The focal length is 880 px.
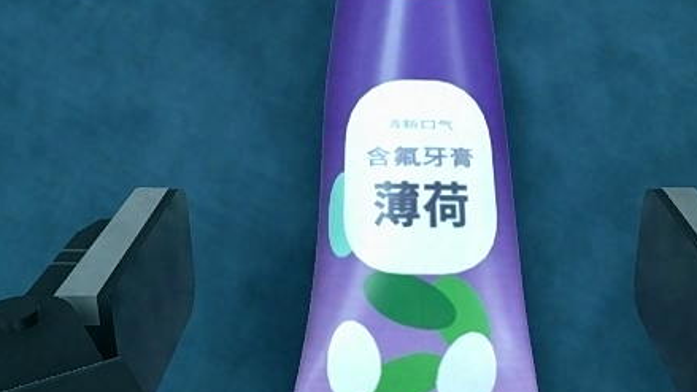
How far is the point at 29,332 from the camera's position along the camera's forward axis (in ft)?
0.314

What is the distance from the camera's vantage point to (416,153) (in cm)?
16.0

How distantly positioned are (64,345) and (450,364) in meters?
0.085

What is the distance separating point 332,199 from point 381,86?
0.91 inches

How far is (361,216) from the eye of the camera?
6.35 inches

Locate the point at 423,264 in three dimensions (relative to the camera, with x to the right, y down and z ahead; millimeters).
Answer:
(14, 12, 160)

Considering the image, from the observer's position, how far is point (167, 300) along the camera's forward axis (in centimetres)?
12.9

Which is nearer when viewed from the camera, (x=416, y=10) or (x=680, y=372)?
(x=680, y=372)

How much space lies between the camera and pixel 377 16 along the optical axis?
0.159 meters

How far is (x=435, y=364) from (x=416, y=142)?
0.041m

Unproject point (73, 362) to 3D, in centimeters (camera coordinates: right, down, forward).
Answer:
(-2.7, 1.7, 9.0)

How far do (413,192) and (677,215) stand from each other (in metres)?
0.052

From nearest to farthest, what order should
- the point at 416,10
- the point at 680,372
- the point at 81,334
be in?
the point at 81,334 < the point at 680,372 < the point at 416,10

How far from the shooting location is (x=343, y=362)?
0.532 ft

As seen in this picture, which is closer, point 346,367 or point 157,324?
point 157,324

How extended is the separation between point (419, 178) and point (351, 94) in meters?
0.020

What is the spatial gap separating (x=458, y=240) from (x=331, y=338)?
30mm

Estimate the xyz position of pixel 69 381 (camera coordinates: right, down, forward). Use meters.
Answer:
(-0.024, 0.016, 0.078)

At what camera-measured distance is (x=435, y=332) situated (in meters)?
0.160

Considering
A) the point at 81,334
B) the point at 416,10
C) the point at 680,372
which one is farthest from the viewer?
the point at 416,10

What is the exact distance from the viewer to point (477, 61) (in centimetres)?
16.1

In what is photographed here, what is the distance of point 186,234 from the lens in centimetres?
14.0
